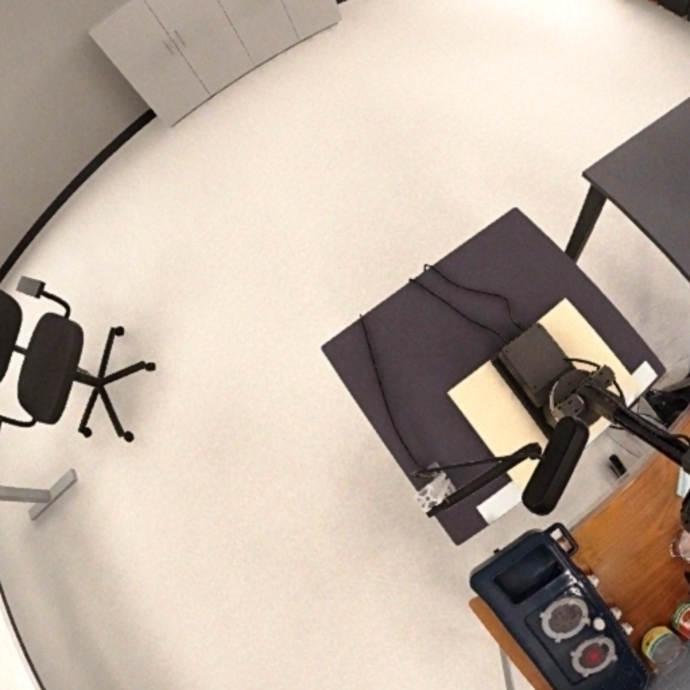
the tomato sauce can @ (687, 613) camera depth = 0.38 m
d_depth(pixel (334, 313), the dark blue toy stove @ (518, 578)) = 1.03 m
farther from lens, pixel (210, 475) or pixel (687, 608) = Pixel (210, 475)
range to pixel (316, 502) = 1.37 m
